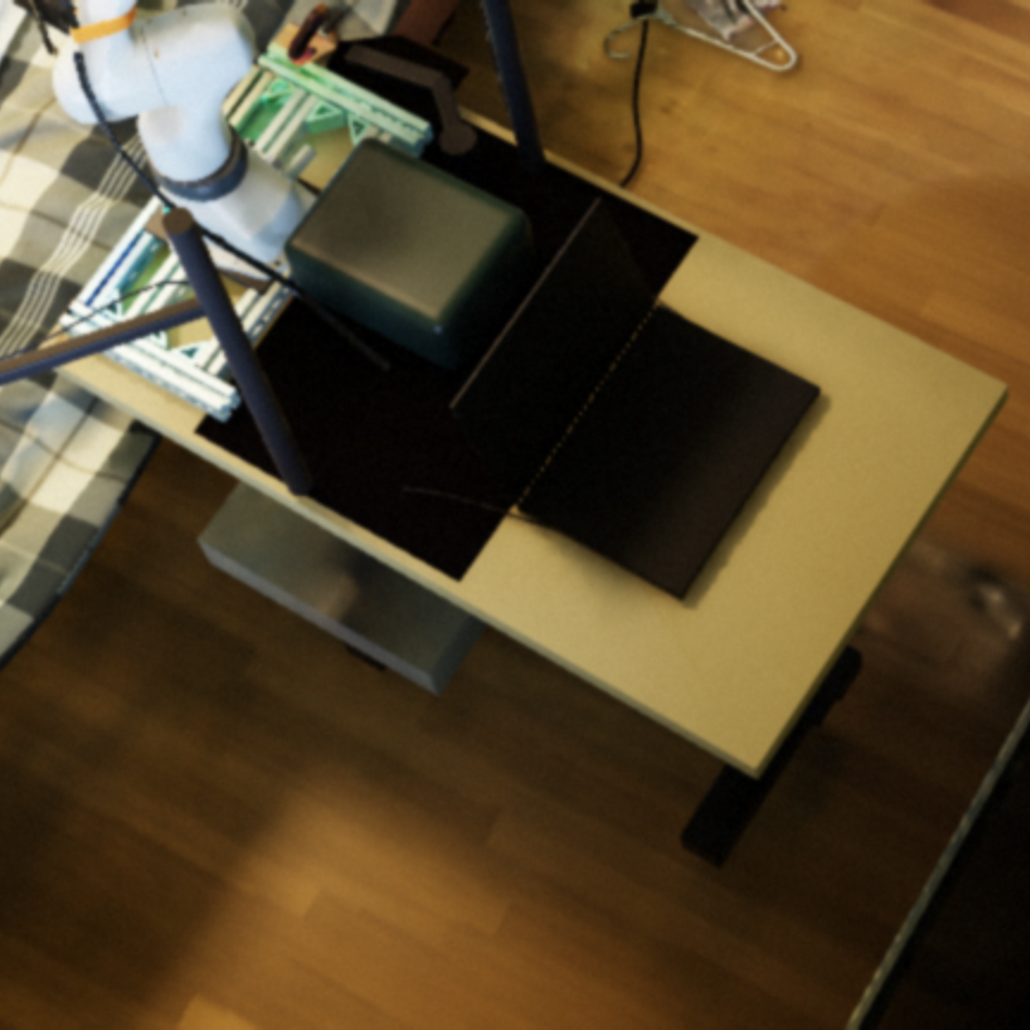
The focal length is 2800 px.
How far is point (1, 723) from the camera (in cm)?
436.6
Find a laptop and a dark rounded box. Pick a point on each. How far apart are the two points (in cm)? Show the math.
Laptop: pixel (695, 456), depth ≈ 358.2 cm
Dark rounded box: pixel (427, 284), depth ≈ 361.3 cm
Gap across the image ≈ 40.8 cm
Depth gap = 361.3 - 358.2 = 3.1 cm
Distance = sqrt(gap across the image^2 + depth gap^2) = sqrt(40.8^2 + 3.1^2) = 40.9 cm
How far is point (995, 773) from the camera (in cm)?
402.5
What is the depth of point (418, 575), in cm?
358.9
